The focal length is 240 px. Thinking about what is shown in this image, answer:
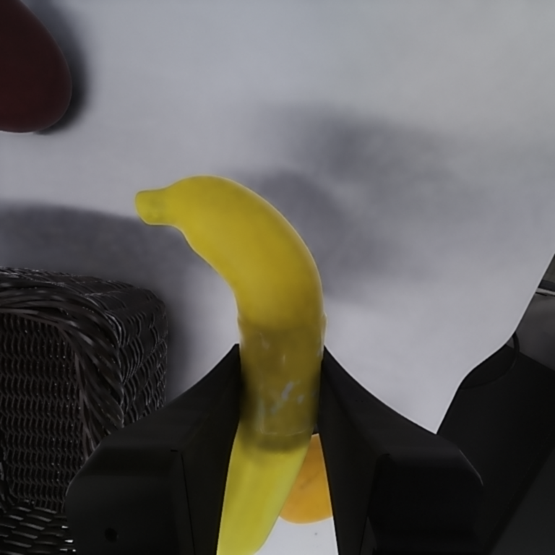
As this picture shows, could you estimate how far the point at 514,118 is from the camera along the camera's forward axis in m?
0.162

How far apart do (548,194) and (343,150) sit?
152 mm

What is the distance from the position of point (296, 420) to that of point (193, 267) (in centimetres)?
14.3

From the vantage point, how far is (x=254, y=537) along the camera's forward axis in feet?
0.328

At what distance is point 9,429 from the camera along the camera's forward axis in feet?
0.698

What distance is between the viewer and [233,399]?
0.290ft

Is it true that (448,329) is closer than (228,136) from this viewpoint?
No

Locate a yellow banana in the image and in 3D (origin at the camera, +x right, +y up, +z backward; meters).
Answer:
(282, 373), at (0.002, -0.033, -0.082)

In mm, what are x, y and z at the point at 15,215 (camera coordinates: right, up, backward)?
(-207, 49, -187)

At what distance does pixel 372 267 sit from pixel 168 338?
0.182m

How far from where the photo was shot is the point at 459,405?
0.423 meters

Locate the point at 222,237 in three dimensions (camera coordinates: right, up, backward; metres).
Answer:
(-0.017, 0.013, -0.075)

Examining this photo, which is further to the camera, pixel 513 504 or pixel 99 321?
pixel 513 504

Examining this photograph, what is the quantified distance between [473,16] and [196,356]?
312mm

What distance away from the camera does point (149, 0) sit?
154 millimetres

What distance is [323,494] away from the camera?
0.184 m

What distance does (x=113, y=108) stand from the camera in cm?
16.8

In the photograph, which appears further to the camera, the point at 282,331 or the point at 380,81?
the point at 380,81
